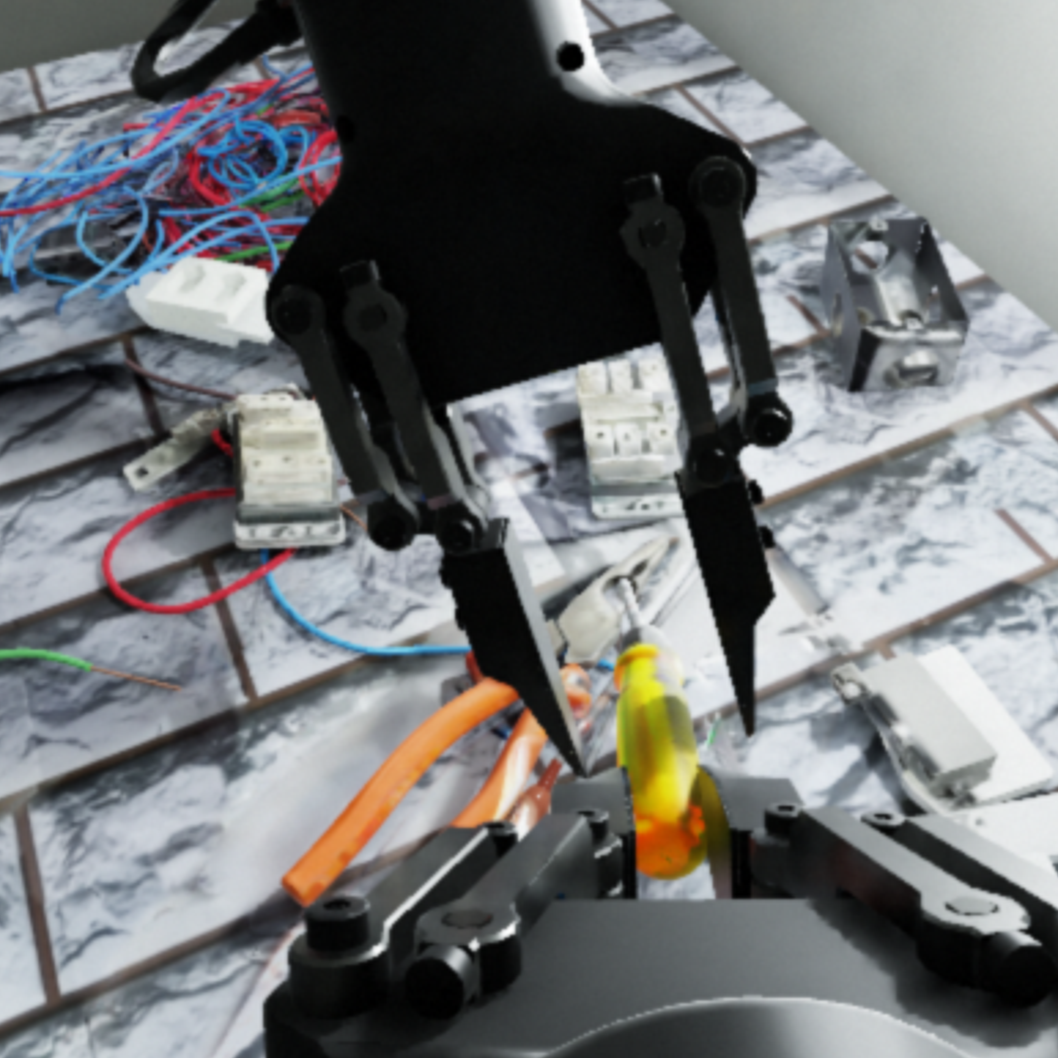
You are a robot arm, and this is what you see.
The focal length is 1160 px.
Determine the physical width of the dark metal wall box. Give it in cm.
7.1 centimetres
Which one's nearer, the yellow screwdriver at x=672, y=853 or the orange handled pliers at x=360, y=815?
the yellow screwdriver
